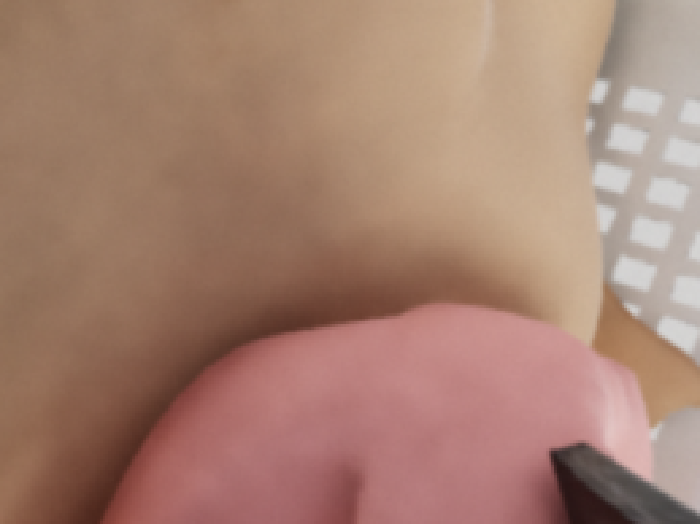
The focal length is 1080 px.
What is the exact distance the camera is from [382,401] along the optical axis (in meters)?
0.134

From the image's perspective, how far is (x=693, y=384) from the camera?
250 mm

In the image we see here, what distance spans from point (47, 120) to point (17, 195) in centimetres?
1.1

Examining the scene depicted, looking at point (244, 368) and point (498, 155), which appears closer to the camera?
point (244, 368)

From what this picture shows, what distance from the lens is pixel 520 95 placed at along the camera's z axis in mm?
207

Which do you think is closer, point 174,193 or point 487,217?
point 174,193

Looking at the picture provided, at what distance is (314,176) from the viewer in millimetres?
158

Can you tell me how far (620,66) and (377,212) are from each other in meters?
0.138

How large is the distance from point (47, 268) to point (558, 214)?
10.5 cm

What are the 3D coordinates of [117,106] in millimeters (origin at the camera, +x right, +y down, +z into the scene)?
(-32, -22, 148)

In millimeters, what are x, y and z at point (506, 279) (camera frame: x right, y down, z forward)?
(27, 3, 195)

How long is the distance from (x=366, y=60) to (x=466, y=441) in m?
0.062

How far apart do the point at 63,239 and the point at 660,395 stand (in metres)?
0.155

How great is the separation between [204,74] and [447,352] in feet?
0.168

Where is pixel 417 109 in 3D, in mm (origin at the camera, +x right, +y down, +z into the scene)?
(10, -24, 170)

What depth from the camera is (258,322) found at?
6.18 inches

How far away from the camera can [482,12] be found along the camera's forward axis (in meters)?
0.179

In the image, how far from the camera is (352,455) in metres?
0.130

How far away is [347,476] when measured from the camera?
0.131 m

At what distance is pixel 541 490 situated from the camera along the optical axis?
0.406ft
